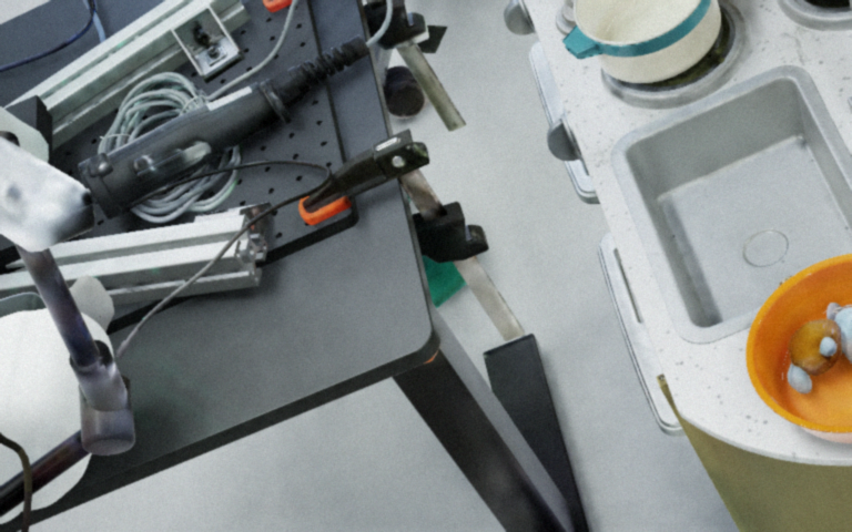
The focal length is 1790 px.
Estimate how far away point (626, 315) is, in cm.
163.7
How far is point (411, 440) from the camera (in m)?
2.22
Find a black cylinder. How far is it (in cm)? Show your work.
Location: (173, 154)
Opposite edges: (91, 193), (365, 45)
Size in the image = √((365 - 91)² + (193 - 45)²) = 311 px
True size ≈ 25.1 cm
Distance from the camera = focal length · true size / size in the image = 1790 · 25.1 / 311 = 144.5 cm
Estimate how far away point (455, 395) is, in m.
1.72
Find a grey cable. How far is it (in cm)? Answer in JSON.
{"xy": [137, 98], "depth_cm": 150.0}
